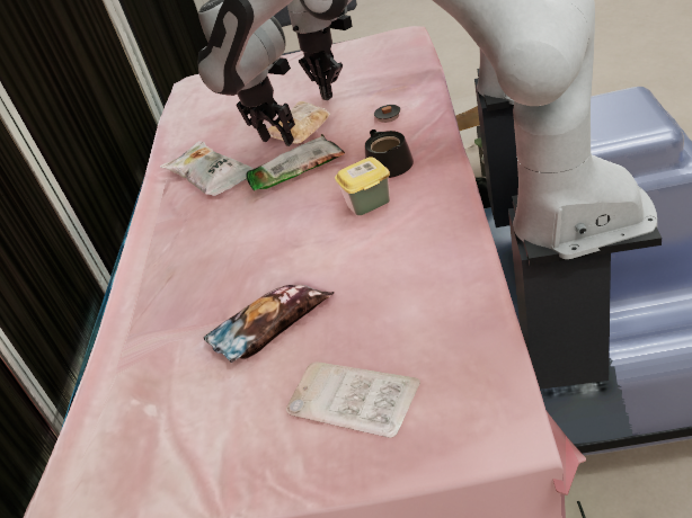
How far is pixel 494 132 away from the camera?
1594mm

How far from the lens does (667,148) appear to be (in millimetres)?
1303

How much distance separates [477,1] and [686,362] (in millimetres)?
845

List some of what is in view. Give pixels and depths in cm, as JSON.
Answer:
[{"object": "yellow-lidded box", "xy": [370, 187], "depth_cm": 132.6}, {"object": "blister pack", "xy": [346, 389], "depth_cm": 103.4}]

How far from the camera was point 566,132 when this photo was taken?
1040mm

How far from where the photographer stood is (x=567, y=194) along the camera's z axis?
1106 mm

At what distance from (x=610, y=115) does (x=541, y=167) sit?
14.97 inches

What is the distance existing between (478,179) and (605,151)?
84.9cm

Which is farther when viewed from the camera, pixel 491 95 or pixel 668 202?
pixel 491 95

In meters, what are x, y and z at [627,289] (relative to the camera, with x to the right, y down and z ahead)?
(0.578, 0.064, 1.495)

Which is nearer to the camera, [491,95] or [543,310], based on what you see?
[543,310]

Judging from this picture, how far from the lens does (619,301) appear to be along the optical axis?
4.941 feet

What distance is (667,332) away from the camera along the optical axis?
1.42 metres

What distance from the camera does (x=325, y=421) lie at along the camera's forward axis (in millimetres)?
1011

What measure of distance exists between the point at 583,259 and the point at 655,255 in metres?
0.35

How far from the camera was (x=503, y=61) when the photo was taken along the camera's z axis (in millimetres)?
929

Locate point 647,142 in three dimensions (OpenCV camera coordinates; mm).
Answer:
(540, -209, 1303)

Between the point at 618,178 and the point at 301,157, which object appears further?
the point at 301,157
